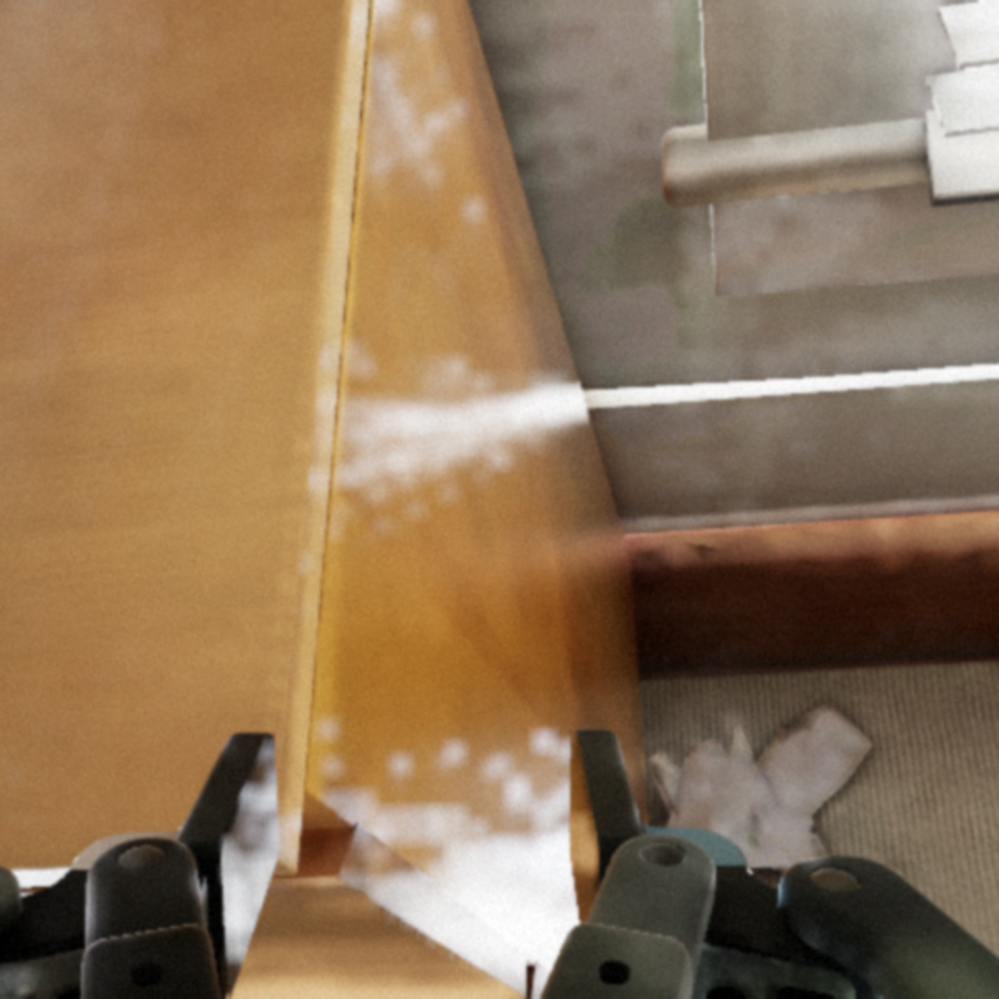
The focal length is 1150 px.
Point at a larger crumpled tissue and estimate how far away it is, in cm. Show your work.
Position in the image: (818, 758)
Endpoints: (666, 822), (852, 772)
Span in pixels = √((852 - 666)² + (822 - 772)²) = 193 px
Actual span ≈ 16.8 cm
Distance = focal length × actual span / span in pixels = 1150 × 16.8 / 193 = 100.1 cm
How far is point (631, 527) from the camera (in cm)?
117.0
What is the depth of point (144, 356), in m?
0.322
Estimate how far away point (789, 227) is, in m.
0.719
